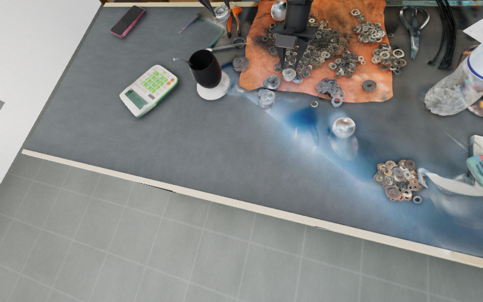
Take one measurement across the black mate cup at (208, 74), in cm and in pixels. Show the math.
Actual span ~ 8.0 cm
Edges: (194, 79), (221, 70)
Span in the image = sqrt((221 - 194)**2 + (79 - 70)**2) = 28 px
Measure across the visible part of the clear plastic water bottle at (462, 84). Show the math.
Actual span ~ 7.9 cm
Edges: (452, 73), (477, 100)
Span in the image = sqrt((477 - 452)**2 + (100 - 73)**2) = 37 px
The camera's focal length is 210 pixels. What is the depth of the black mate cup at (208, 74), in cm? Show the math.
Depth = focal length * actual span / span in the image = 210 * 8.0 / 28 = 60.0 cm
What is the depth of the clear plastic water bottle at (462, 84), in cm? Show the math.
Depth = focal length * actual span / span in the image = 210 * 7.9 / 37 = 44.8 cm
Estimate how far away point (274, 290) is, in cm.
136.4
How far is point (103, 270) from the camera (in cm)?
161.5
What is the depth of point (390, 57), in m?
0.57
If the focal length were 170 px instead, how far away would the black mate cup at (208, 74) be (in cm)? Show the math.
Depth = focal length * actual span / span in the image = 170 * 8.0 / 28 = 48.6 cm
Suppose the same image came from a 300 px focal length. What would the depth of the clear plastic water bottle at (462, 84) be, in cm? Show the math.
Depth = focal length * actual span / span in the image = 300 * 7.9 / 37 = 64.1 cm
